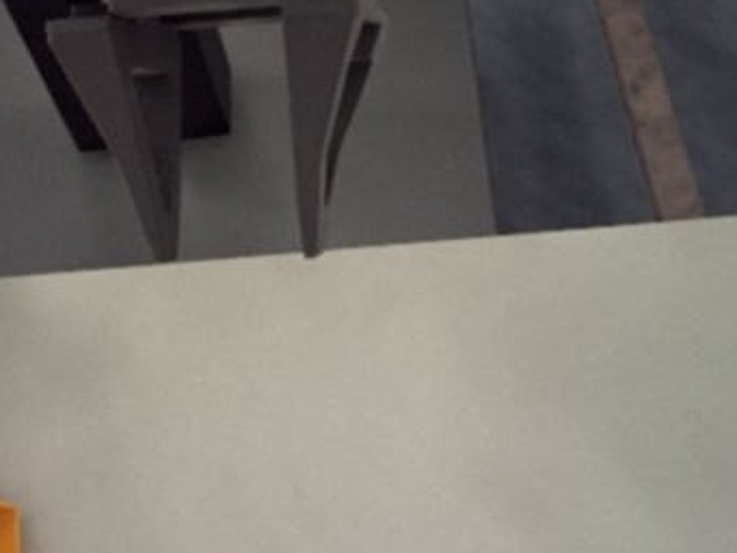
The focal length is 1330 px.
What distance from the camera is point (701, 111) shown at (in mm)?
1464

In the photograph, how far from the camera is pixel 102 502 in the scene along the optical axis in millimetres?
460

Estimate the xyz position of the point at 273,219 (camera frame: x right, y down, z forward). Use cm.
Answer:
(-8.4, -5.0, 116.3)

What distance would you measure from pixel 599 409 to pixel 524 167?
101.4cm

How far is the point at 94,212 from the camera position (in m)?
1.189

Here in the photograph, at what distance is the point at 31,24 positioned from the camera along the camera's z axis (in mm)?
1076

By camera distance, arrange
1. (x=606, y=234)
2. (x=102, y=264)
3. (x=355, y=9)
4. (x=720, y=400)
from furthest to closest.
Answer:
(x=102, y=264) > (x=606, y=234) > (x=720, y=400) > (x=355, y=9)

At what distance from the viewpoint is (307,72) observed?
368 millimetres

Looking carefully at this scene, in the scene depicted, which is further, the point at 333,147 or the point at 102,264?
the point at 102,264

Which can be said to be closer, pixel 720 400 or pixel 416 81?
pixel 720 400

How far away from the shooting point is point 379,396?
46.8 centimetres

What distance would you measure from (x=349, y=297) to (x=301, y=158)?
0.118 m

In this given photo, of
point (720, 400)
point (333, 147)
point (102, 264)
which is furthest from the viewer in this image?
point (102, 264)

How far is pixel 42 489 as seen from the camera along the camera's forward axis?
0.465 metres

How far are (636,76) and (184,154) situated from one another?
1.515 ft

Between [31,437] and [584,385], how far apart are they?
7.77 inches

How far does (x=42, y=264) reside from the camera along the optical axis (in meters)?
1.167

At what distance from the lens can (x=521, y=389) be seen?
1.520ft

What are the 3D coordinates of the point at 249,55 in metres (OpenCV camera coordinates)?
(-0.114, -0.212, 1.264)

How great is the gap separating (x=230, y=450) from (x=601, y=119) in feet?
3.544

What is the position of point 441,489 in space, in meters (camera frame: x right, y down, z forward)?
(0.024, 0.071, 0.448)

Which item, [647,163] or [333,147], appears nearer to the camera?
[333,147]

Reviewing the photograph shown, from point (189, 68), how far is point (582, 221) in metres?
0.485
